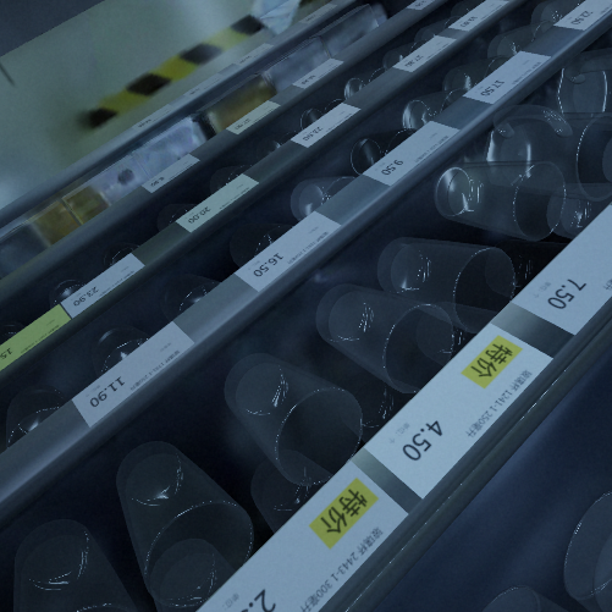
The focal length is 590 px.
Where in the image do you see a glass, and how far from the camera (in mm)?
(382, 327), 427 mm

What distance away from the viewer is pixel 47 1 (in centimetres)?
117.2

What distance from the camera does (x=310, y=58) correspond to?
1296 mm

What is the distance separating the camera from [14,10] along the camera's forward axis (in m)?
1.148

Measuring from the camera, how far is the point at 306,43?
130.2 centimetres

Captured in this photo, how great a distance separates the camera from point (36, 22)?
1.172 m

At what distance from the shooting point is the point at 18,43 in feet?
3.828

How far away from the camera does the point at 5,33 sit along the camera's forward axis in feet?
3.777
